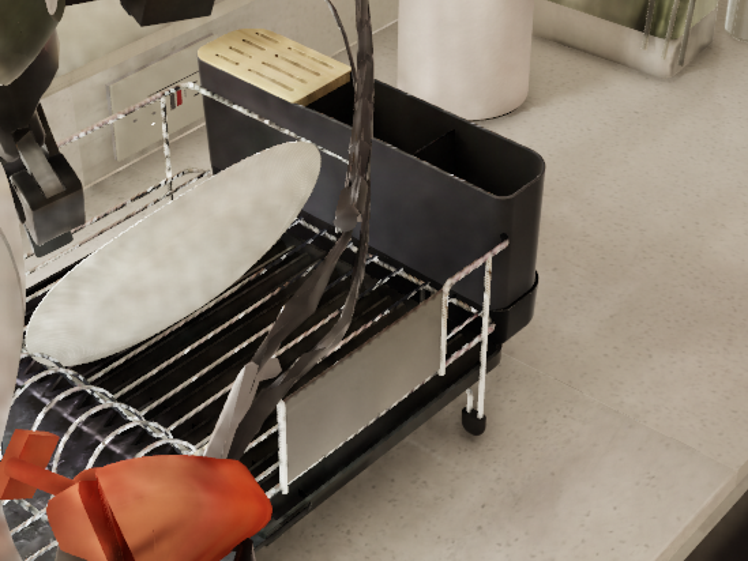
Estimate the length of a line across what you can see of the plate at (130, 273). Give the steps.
Physical size ≈ 22.2 cm
Edges: (31, 354), (319, 166)
Apparent size = sqrt((319 - 31)^2 + (354 - 166)^2) = 344 px
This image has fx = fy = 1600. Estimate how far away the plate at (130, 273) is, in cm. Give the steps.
Distance = focal length * physical size / apparent size = 1600 * 22.2 / 344 = 103.3 cm
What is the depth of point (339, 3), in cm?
159.6
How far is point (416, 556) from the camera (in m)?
1.065
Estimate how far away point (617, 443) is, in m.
1.168
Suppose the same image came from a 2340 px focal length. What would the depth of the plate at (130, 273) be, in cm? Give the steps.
Distance = focal length * physical size / apparent size = 2340 * 22.2 / 344 = 151.0 cm
